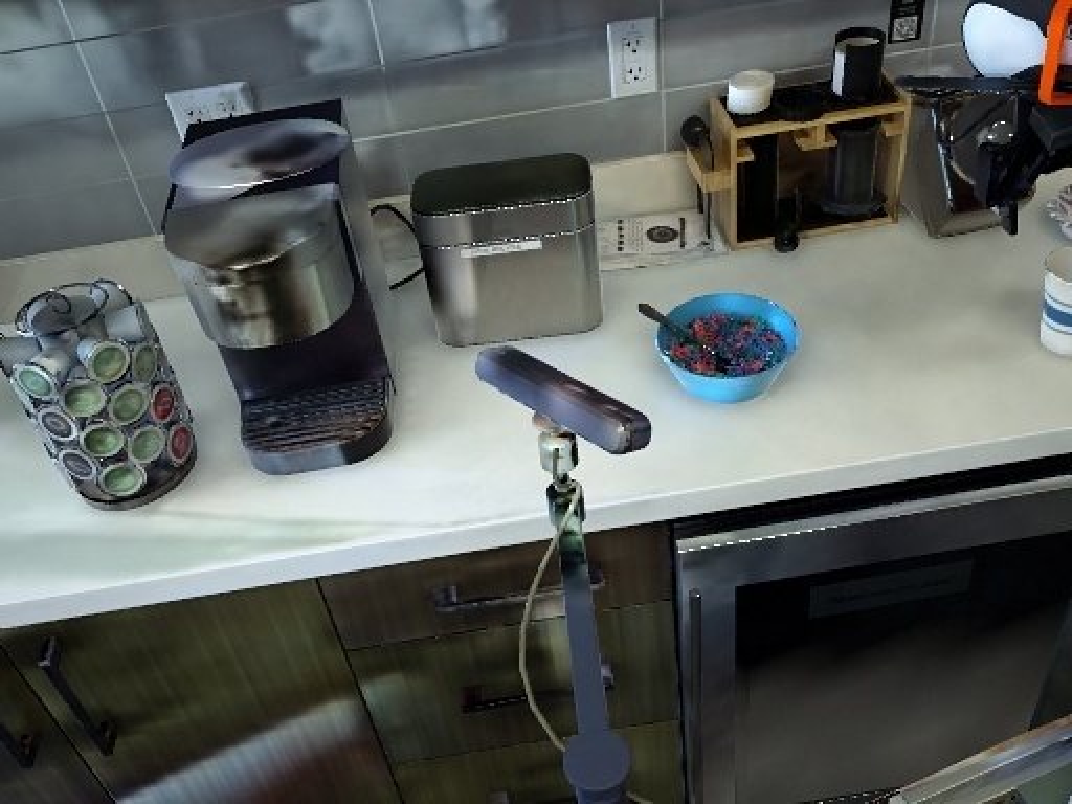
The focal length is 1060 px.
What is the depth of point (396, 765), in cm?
153.4
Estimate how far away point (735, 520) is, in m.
1.259
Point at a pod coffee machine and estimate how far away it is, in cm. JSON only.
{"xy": [287, 225], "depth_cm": 114.5}
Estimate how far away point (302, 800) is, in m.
1.565
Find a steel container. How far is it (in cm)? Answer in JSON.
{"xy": [467, 231], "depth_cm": 135.7}
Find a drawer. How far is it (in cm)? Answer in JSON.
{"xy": [451, 683], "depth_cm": 142.4}
